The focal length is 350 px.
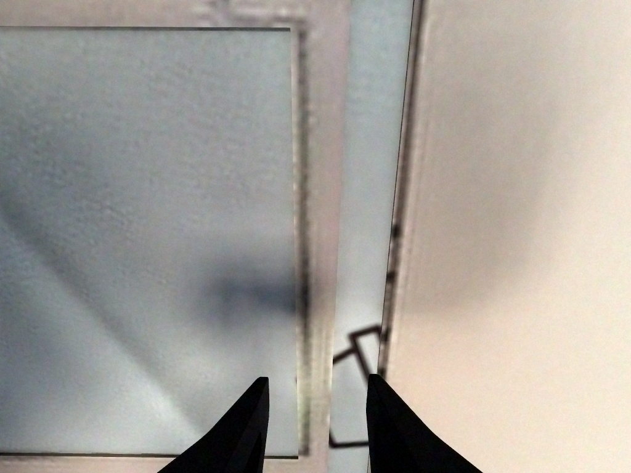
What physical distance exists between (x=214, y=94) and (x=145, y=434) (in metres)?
0.149

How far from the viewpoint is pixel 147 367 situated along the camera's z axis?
0.474 ft

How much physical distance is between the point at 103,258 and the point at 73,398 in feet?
0.232

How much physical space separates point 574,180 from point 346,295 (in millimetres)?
86

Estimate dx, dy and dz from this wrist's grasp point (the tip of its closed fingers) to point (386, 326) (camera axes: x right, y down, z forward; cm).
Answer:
(2.7, -1.3, 2.9)

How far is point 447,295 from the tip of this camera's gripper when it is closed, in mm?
60

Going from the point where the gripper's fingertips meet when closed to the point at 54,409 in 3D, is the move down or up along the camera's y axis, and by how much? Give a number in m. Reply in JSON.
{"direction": "down", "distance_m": 0.028}

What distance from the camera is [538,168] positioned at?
0.114 meters

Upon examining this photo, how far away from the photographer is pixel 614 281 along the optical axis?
12.8 cm

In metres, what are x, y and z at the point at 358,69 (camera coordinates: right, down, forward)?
(0.013, -0.051, 0.106)

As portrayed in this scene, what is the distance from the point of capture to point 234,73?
0.351 feet

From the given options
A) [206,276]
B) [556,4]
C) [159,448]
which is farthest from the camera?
[159,448]

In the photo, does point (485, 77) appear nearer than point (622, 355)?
Yes

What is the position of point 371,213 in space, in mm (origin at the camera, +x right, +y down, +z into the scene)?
(19, -8, 121)

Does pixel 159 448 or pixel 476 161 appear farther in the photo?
pixel 159 448

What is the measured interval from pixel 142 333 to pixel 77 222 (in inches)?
1.92

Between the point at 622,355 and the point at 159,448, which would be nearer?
the point at 622,355

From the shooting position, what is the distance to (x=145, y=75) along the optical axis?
0.352ft

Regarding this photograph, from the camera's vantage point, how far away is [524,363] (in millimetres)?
140

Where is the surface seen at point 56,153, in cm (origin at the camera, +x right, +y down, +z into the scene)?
(-8.6, -2.7, 11.6)

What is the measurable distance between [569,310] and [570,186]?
0.160 feet

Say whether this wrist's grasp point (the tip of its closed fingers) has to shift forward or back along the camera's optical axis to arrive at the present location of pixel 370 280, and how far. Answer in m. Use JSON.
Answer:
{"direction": "forward", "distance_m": 0.024}

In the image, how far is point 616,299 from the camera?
5.12 inches

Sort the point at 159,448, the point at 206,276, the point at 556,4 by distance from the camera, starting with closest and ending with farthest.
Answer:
1. the point at 556,4
2. the point at 206,276
3. the point at 159,448

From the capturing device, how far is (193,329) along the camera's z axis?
0.453ft

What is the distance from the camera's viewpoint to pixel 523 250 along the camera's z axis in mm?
124

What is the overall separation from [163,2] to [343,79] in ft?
0.183
